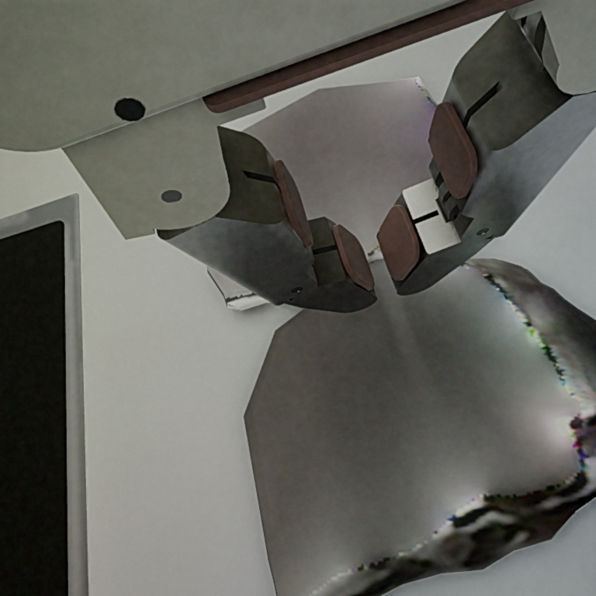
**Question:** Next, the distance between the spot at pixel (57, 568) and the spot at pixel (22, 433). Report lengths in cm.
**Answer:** 8.8 centimeters

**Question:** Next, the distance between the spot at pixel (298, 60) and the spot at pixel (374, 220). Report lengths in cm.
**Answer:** 19.8 centimeters

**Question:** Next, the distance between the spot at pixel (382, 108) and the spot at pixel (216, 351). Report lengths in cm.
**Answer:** 20.4 centimeters

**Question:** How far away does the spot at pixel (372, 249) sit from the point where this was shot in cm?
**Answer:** 26.2 centimeters

